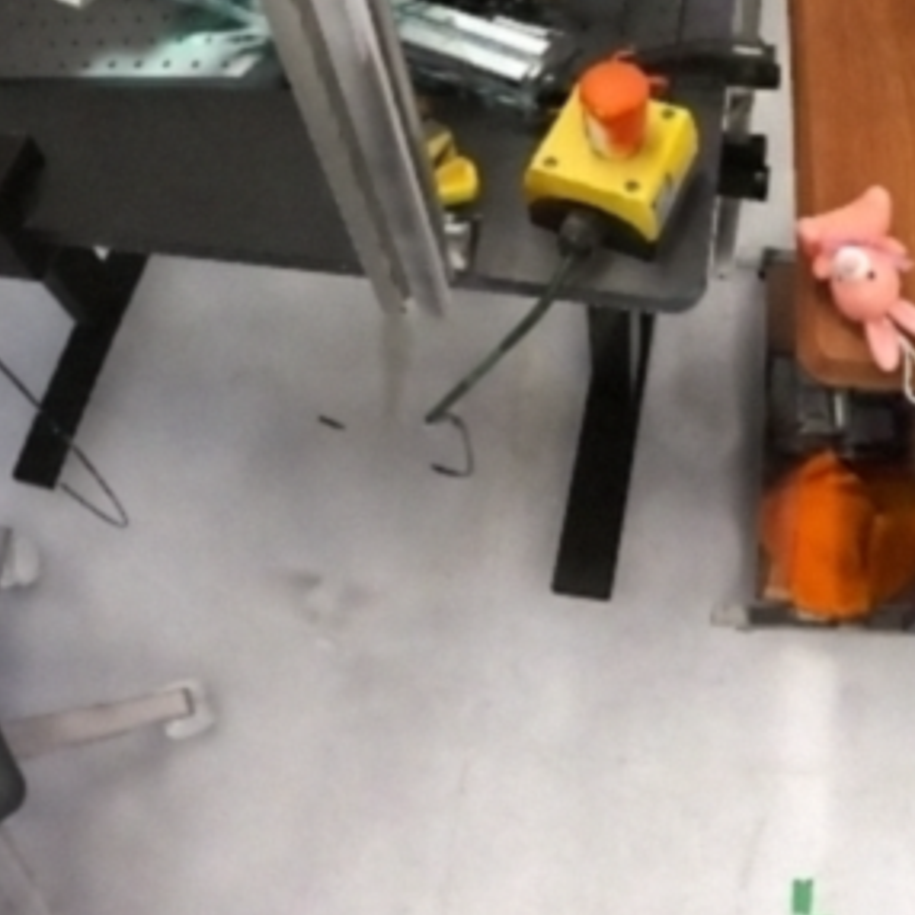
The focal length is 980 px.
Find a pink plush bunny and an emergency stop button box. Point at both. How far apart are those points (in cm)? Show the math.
Pink plush bunny: pixel (852, 254), depth ≈ 45.4 cm
Emergency stop button box: pixel (612, 164), depth ≈ 52.5 cm
Gap in the image plane ≈ 12.4 cm
Depth gap = 52.5 − 45.4 = 7.1 cm
Straight-line distance = √(gap in the image plane² + depth gap²) = √(12.4² + 7.1²) = 14.3 cm
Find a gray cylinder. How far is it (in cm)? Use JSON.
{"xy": [590, 4], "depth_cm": 63.1}
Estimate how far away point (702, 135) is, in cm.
60.5
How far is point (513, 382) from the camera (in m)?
1.319
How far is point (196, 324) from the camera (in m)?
1.397
